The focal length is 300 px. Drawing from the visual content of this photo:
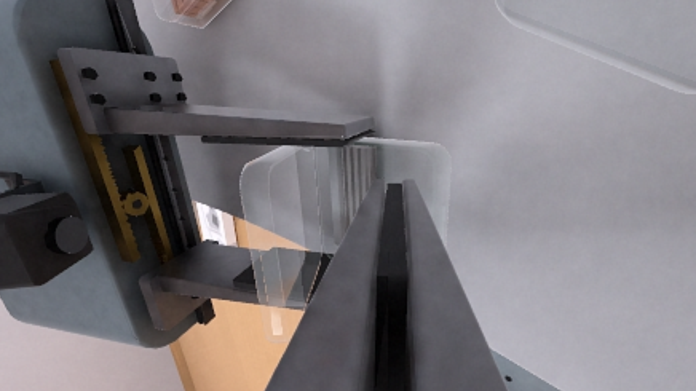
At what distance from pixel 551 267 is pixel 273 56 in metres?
0.144

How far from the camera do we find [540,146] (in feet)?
0.257

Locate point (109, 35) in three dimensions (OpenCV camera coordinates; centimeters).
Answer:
(-8.9, -6.2, 13.1)

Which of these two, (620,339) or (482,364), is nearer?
(482,364)

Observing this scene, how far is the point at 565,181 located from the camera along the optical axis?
0.076m

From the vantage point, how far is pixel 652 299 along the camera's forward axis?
6.8cm

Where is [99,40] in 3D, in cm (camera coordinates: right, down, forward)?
(-9.0, -5.9, 12.8)

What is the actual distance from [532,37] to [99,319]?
0.670 feet

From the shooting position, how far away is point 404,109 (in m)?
0.105

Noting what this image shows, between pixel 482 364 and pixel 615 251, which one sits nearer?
pixel 482 364

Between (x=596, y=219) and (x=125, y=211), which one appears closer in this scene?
(x=596, y=219)

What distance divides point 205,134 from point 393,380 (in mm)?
92

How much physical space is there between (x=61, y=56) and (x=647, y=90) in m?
0.169

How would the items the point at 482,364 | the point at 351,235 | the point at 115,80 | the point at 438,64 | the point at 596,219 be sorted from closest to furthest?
1. the point at 482,364
2. the point at 351,235
3. the point at 596,219
4. the point at 438,64
5. the point at 115,80

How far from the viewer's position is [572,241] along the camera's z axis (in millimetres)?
78

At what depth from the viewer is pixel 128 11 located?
0.132 metres

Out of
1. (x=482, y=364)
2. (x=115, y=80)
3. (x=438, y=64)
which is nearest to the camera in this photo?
(x=482, y=364)

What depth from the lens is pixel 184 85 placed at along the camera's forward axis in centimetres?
20.9

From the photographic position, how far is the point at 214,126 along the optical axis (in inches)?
3.99

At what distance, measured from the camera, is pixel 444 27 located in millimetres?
90

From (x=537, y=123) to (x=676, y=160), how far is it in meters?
0.032

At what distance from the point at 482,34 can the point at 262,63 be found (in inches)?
4.19

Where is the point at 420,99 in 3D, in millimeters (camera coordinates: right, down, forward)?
(27, -33, 100)
